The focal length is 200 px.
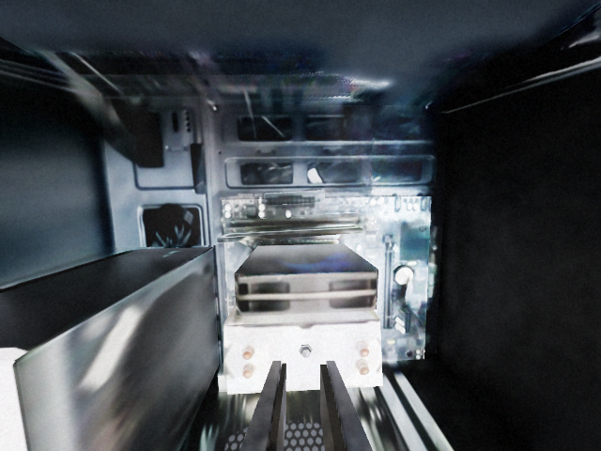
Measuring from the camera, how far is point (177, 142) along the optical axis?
7.90 inches

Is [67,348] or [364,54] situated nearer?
[67,348]

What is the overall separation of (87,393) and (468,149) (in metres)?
0.323

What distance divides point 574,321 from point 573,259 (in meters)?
0.040

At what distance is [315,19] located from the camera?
0.120 metres

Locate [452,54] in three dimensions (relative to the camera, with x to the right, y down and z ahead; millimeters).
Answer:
(112, -126, 151)

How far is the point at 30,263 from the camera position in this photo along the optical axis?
0.141m

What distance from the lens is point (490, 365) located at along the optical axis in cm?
18.6

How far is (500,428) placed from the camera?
0.172 m

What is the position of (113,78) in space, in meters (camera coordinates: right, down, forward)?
(-0.158, -0.124, 0.172)

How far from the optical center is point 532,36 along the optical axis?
13.5cm

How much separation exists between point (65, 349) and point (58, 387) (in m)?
0.014

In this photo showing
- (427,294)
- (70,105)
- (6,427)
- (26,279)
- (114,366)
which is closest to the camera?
(6,427)

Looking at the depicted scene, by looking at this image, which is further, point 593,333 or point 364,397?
point 364,397

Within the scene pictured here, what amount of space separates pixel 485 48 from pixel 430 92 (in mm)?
57

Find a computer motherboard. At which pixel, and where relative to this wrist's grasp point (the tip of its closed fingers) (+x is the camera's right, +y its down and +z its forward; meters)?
(287, 267), offset (-0.010, -0.050, 0.033)

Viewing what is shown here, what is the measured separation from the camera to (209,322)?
8.66 inches

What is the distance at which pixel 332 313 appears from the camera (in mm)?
120
